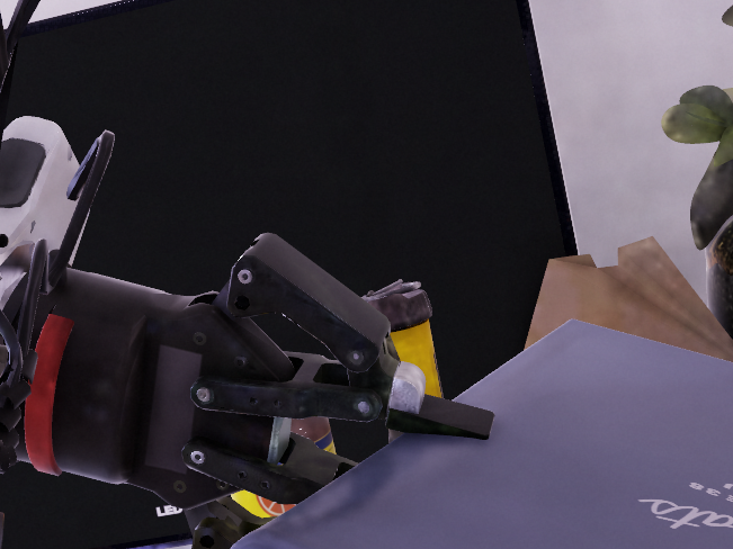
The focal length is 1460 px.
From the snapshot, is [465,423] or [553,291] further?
[553,291]

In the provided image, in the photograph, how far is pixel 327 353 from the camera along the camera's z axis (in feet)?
4.954

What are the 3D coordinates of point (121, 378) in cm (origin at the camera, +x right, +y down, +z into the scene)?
(-8.6, 3.6, 50.7)

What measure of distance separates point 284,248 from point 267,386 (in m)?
0.050

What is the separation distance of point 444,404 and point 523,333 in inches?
37.60

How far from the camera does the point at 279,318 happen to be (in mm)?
1517

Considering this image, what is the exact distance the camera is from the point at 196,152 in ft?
4.986

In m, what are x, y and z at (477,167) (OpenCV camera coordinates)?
(0.112, -0.108, 1.467)

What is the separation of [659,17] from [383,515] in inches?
51.46

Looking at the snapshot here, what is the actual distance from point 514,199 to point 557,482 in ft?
3.246

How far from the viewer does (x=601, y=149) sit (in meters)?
1.689

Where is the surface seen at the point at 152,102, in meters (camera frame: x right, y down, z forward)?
(-0.224, -0.179, 1.525)

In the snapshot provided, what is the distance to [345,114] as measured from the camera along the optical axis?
4.882 ft

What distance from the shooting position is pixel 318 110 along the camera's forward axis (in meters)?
1.493

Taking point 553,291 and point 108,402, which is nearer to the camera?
point 108,402

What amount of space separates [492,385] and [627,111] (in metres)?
1.167

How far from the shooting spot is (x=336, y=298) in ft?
1.680

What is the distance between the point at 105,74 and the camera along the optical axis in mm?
1532

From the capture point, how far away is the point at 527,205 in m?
1.461

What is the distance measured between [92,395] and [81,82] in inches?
42.50
